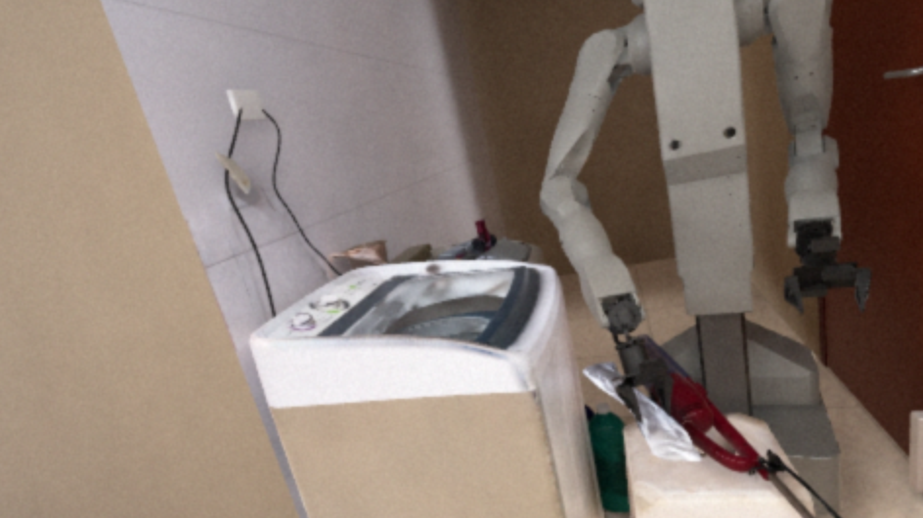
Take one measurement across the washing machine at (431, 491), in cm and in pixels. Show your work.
Real span ≈ 72.3 cm
Opposite edges: (307, 514), (594, 463)
Apparent span = √((594 − 307)² + (514 − 463)²) = 291 px
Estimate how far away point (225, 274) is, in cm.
123.2
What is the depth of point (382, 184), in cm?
215.6
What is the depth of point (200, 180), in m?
1.198
